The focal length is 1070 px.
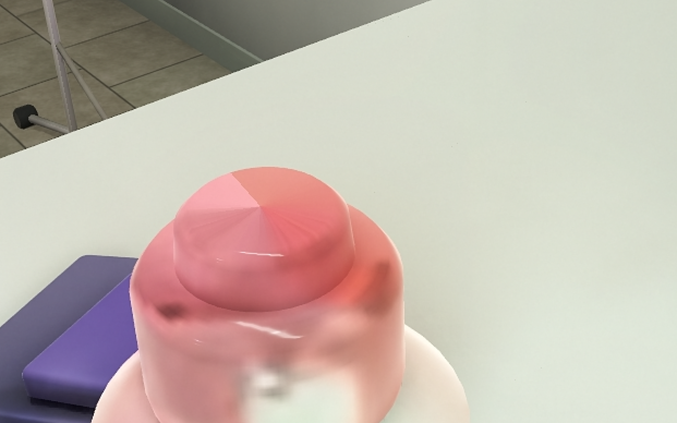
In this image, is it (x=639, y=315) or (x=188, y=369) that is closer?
(x=188, y=369)

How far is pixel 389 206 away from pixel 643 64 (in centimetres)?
19.2

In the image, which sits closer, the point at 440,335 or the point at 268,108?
the point at 440,335

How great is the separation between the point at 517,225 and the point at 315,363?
0.27 m

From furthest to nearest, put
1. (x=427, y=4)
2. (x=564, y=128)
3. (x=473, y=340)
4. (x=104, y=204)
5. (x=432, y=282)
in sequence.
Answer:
1. (x=427, y=4)
2. (x=564, y=128)
3. (x=104, y=204)
4. (x=432, y=282)
5. (x=473, y=340)

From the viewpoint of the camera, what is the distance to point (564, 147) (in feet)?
1.70

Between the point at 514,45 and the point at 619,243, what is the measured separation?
19.1cm

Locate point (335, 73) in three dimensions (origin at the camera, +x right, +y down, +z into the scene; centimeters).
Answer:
(-0.2, -7.5, 58.9)

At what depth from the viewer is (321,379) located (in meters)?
0.21

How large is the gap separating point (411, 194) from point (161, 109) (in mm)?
153

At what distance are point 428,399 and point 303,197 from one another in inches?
2.27

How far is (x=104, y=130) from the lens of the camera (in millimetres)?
546

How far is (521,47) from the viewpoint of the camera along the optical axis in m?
0.61

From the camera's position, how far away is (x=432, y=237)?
0.46 meters

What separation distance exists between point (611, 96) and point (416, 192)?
134 millimetres

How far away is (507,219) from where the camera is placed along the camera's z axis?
47.0 centimetres

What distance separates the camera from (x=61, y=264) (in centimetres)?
45.4

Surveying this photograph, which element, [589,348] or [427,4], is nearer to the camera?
[589,348]

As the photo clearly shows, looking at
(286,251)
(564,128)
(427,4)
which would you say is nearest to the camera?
(286,251)

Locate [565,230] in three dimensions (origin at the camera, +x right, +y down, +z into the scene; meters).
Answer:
(0.097, 0.008, 0.462)

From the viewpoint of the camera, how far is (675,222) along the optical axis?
46.4 cm

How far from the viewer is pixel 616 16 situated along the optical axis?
635mm

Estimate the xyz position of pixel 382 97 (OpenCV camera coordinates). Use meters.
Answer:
(0.023, -0.060, 0.565)
